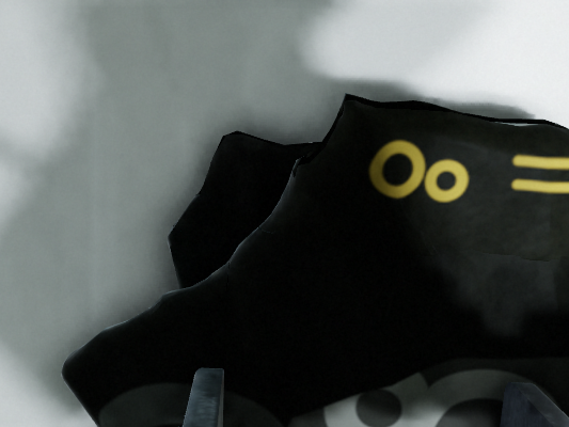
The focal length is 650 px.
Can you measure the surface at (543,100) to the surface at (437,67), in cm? approx 3.1 cm
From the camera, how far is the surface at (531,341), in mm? 160 mm or so.
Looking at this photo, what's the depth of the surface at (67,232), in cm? Approximately 17.9 cm.
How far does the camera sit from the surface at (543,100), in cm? Close to 17.9 cm.
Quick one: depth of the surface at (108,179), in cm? Estimated at 17.7 cm.
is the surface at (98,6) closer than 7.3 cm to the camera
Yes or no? no
